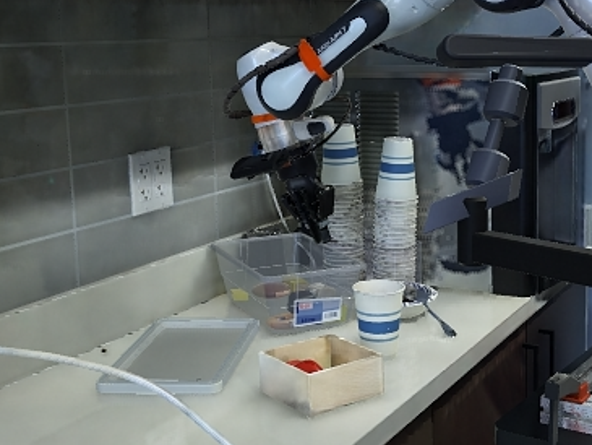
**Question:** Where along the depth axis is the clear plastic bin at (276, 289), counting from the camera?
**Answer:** 1.72 metres

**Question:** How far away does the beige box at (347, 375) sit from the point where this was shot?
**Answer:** 1.41 metres

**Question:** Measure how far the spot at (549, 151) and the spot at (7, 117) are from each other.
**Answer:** 1.13 metres

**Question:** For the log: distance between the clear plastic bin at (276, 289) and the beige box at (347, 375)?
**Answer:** 0.34 metres

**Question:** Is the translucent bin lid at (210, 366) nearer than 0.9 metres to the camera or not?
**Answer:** nope

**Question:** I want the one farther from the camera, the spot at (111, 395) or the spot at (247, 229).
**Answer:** the spot at (247, 229)

